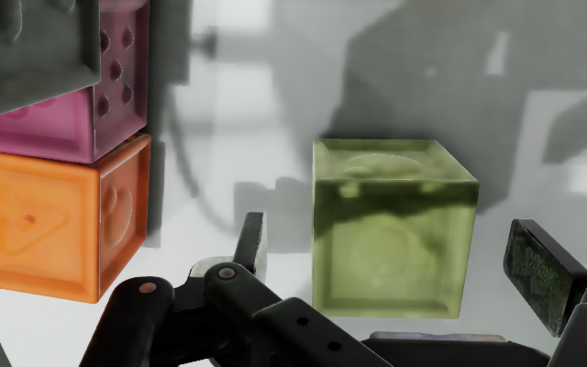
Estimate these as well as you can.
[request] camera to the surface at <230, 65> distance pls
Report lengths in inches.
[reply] Depth: 7.4 inches.
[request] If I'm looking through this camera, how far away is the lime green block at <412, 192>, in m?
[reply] I'd say 0.147 meters.
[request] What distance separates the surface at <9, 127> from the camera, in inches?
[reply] Estimated at 5.8 inches.
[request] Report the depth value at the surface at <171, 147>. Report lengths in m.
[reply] Depth: 0.200 meters.
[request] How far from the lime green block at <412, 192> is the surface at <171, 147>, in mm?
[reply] Best guess: 109 millimeters.
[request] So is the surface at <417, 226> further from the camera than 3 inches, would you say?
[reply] Yes.
